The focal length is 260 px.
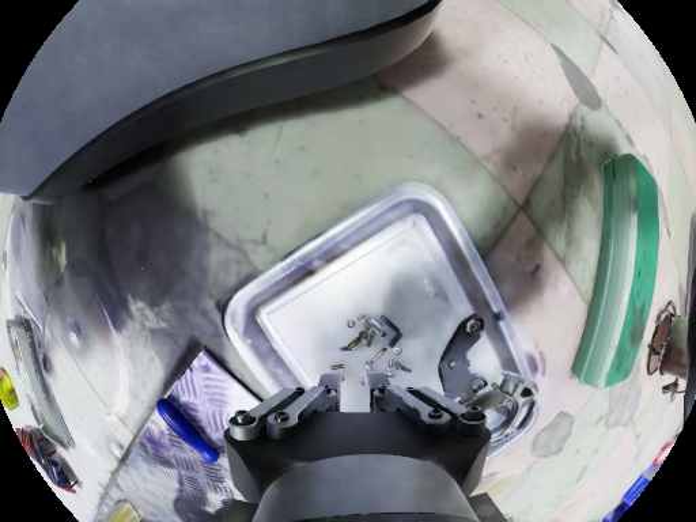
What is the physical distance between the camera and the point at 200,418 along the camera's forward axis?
218mm

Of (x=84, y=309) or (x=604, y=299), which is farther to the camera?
(x=84, y=309)

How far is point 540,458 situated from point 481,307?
29.7cm

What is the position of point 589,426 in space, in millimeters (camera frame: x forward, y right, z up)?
(221, 390, -267)

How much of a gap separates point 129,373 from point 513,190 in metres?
0.483

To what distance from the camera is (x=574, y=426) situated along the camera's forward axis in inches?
8.69

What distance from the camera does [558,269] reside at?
215mm

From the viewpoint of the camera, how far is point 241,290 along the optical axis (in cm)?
19.3

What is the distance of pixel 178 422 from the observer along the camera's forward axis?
197 mm

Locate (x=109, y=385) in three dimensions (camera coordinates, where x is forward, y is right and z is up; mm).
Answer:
(220, -334, -174)

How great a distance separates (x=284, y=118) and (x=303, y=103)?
0.92 inches

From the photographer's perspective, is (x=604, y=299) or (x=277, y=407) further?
(x=604, y=299)

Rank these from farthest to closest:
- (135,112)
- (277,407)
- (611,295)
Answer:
(611,295), (135,112), (277,407)

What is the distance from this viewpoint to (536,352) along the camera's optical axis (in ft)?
0.712

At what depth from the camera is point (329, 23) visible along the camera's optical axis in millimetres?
96

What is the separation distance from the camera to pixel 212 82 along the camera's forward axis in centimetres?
11.4

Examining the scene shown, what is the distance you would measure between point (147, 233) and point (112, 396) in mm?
254
